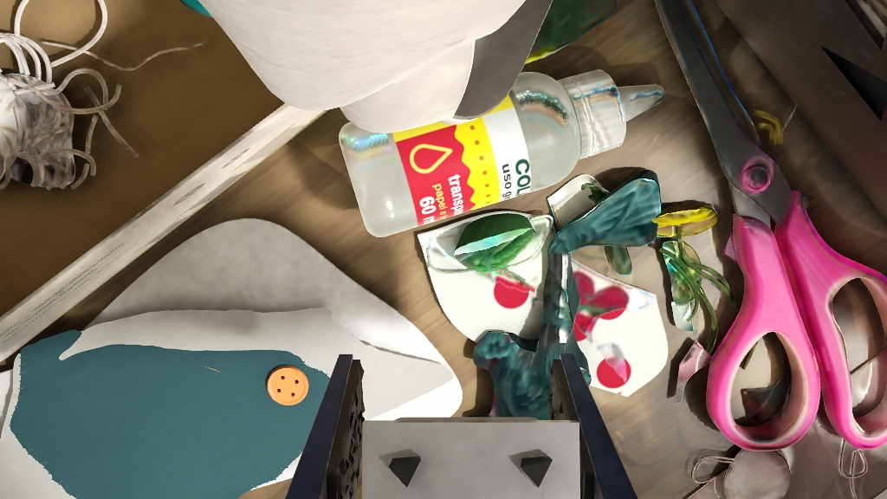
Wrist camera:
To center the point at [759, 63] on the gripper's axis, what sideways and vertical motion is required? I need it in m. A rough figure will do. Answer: It's 0.10 m right and 0.08 m up.
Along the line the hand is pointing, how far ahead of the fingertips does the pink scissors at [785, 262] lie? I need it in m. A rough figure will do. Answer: Roughly 0.07 m.
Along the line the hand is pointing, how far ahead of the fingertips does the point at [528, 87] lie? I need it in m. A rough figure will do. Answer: Roughly 0.05 m.
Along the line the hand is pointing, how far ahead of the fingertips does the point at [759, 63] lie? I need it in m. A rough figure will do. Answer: Roughly 0.08 m.
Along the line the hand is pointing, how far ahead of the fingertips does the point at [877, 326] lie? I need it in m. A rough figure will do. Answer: Roughly 0.07 m.
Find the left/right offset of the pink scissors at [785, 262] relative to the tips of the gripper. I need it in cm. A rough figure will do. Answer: Around 11 cm right.
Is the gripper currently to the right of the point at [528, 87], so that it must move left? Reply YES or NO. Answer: NO
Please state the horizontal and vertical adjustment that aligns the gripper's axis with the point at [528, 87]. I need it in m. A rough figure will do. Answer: Move 0.02 m right and 0.08 m up.
